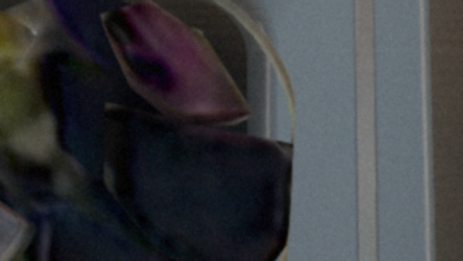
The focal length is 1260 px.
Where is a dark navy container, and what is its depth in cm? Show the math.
Pixel: (246, 186)
Endpoints: (104, 134), (293, 142)
Size in the image = sqrt((293 - 104)^2 + (142 - 134)^2) = 189 px
Physical size ≈ 5.7 cm
Distance from the camera = focal length * physical size / size in the image = 1260 * 5.7 / 189 = 38.0 cm
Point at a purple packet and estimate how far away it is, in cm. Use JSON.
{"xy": [177, 79], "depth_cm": 38.0}
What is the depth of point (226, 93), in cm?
38.2
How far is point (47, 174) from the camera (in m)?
0.395
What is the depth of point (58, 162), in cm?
39.7
